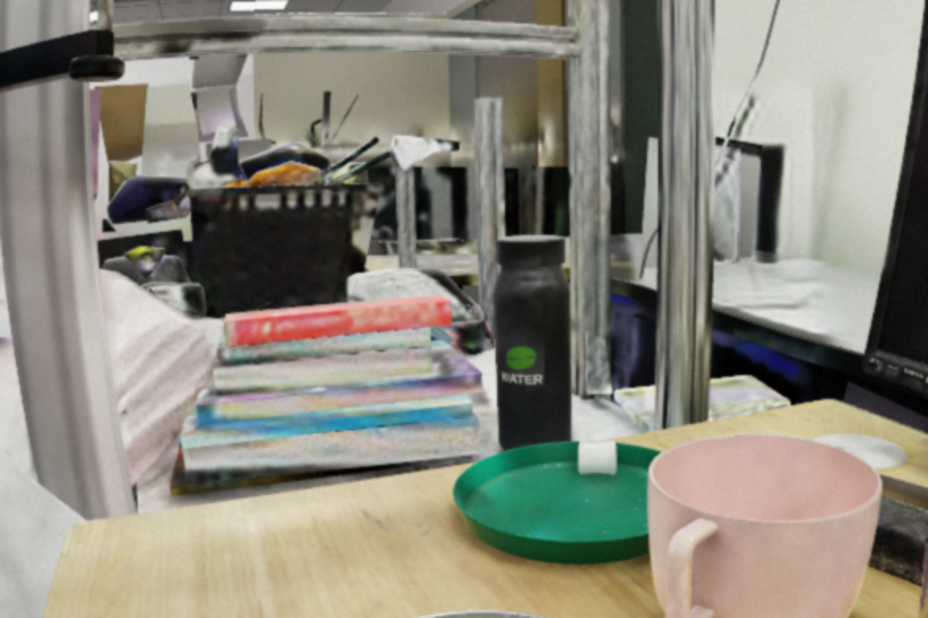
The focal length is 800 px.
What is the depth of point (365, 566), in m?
0.500
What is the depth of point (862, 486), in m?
0.432
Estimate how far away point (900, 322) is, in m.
0.663
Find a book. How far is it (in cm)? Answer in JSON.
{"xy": [463, 380], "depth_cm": 77.8}
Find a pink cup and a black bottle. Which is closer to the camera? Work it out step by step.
Pink cup: at (778, 497), depth ~ 48.3 cm
Black bottle: at (523, 262), depth ~ 78.9 cm
Depths: 48.3 < 78.9
Closer: pink cup
